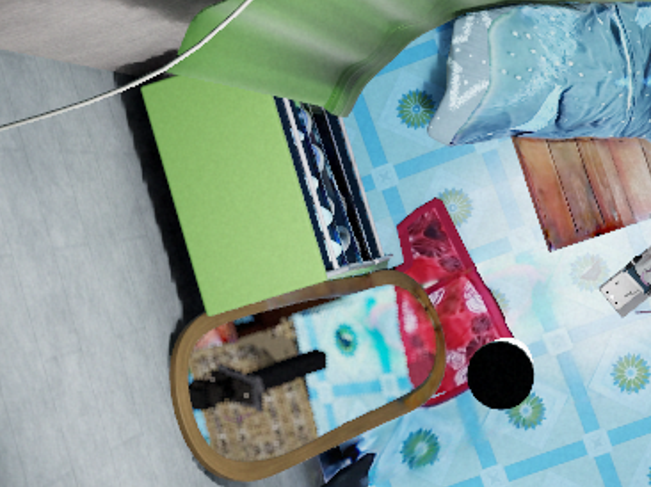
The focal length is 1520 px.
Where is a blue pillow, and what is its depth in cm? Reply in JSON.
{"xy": [591, 70], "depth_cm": 396.2}
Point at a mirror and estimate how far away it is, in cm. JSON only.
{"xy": [285, 347], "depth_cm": 373.8}
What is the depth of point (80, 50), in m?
3.283
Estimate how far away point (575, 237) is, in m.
3.998
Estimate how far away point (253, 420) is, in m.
3.541
